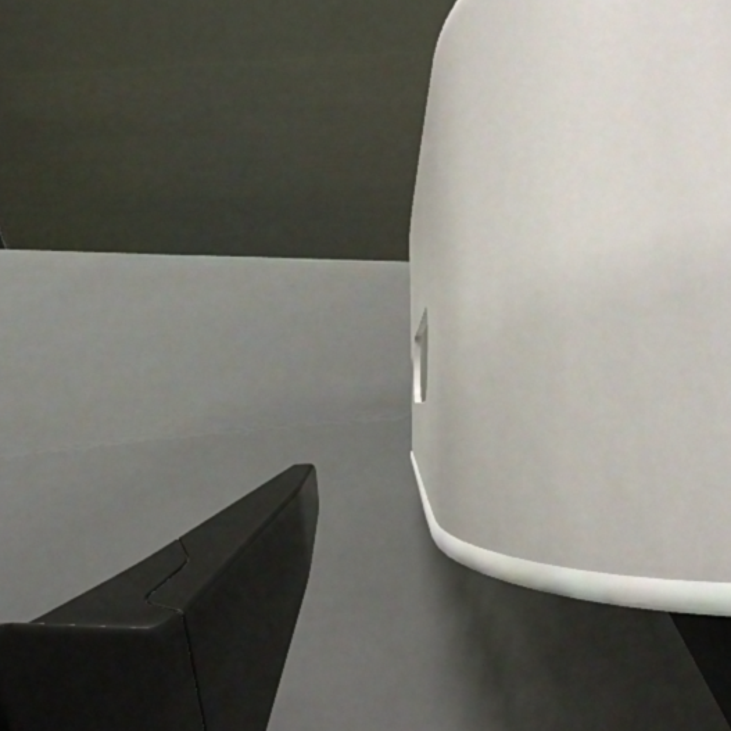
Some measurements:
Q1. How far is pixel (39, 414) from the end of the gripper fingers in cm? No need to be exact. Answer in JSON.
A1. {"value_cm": 27}

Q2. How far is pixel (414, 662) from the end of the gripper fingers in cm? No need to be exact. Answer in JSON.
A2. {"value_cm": 9}

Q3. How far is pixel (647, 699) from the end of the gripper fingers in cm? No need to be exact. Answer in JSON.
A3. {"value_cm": 10}

